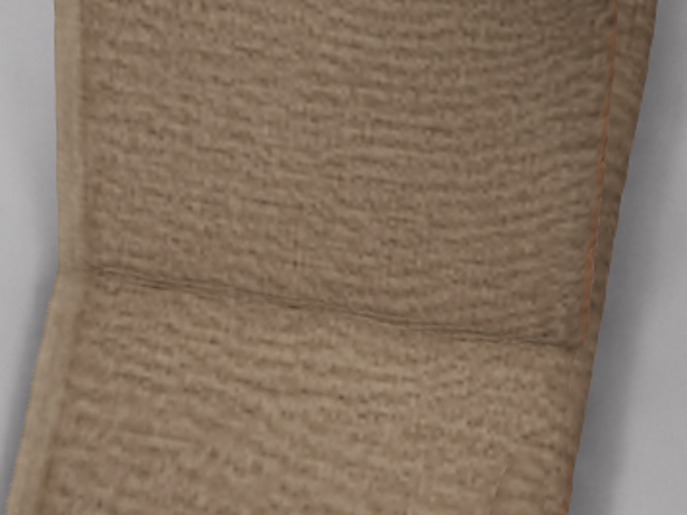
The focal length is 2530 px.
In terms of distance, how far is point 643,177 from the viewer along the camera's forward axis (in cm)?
82.1

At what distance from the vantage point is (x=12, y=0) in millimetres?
843

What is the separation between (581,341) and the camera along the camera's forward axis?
0.778m

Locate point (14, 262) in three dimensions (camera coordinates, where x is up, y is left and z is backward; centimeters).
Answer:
(-0.2, 10.5, -81.0)

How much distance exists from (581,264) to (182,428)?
0.430ft

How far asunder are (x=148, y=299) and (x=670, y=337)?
0.165m

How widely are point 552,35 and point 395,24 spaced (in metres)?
0.045

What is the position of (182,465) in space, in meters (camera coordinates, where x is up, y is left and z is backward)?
(-0.063, 0.049, -0.769)

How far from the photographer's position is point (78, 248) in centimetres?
78.9

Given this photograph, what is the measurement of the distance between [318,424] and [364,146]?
0.287ft

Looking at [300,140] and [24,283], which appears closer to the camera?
[300,140]

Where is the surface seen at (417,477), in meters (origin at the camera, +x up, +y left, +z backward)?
(-0.066, -0.022, -0.764)

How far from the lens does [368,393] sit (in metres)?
0.772

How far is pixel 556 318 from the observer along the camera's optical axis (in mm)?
769

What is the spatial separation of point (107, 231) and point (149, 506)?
8.6 cm

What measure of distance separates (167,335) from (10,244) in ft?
0.217

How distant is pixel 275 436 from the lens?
2.528 ft

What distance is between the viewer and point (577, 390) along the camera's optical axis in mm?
774

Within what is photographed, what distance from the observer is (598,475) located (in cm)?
78.6
